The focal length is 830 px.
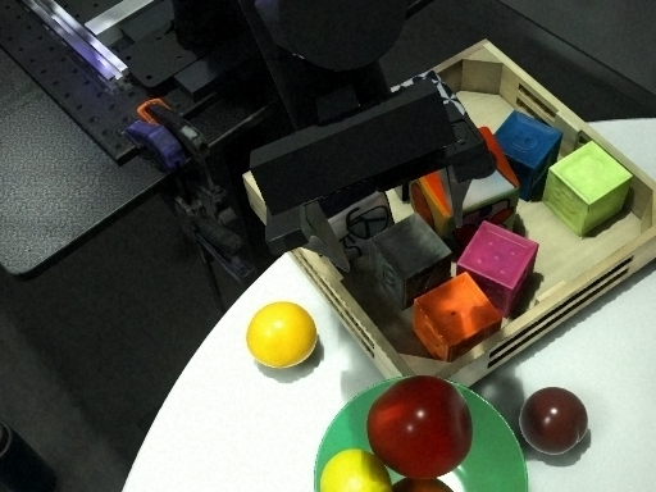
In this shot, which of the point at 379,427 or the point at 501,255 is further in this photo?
the point at 501,255

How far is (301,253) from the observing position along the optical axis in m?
0.75

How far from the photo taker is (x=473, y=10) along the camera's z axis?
203.6 cm

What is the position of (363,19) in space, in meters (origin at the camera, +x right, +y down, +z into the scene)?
(0.015, -0.096, 0.353)

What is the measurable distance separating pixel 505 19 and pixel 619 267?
1411mm

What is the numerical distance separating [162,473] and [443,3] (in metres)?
1.64

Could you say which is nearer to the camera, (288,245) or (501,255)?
(288,245)

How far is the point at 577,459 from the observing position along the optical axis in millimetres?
673

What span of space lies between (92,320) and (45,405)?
0.19 metres

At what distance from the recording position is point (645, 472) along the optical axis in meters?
0.66

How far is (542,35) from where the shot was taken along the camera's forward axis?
77.62 inches

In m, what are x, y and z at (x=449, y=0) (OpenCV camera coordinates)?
(0.301, -0.610, 2.063)

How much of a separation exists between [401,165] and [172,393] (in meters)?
0.40

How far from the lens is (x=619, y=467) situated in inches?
26.26

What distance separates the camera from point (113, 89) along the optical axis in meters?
0.88

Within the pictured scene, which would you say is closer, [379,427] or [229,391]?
[379,427]

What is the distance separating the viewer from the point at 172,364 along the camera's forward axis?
1.57m

